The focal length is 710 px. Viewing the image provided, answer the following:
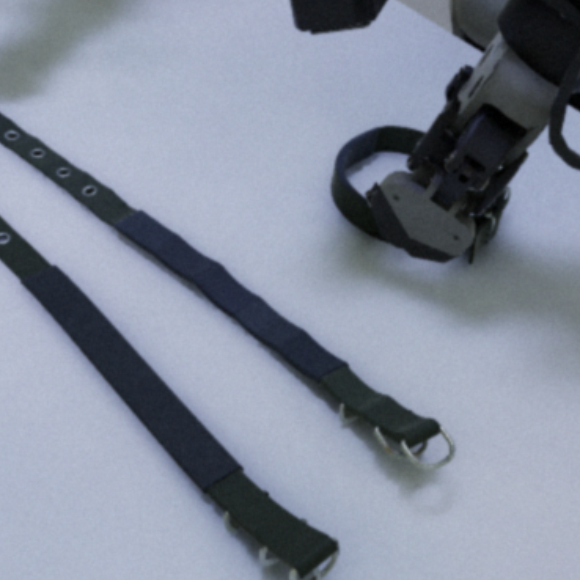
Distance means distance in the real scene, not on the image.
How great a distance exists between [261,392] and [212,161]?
207mm

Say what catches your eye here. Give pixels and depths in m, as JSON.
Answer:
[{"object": "straight black dog collar", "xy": [256, 524], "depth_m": 0.287}]

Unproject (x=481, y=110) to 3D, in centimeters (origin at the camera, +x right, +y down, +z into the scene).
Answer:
(9.4, -8.5, 35.8)

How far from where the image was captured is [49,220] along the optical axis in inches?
17.56

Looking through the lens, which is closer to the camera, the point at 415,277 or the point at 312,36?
the point at 415,277

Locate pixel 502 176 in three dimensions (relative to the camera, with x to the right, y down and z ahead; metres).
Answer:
(0.111, -0.057, 0.376)

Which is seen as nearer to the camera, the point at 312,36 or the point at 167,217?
the point at 167,217

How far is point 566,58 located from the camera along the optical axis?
33.6 cm

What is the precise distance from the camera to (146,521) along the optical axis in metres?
0.303

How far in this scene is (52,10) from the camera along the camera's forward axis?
0.646 m

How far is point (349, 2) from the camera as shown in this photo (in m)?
0.334

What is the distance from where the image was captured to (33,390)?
0.350 metres

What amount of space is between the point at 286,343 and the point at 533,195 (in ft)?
0.824

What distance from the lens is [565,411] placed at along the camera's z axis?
1.227 feet

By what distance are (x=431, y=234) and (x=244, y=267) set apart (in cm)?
11.2

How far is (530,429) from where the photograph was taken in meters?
0.362

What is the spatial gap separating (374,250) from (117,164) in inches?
7.16

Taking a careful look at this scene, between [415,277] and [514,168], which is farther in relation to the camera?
[415,277]
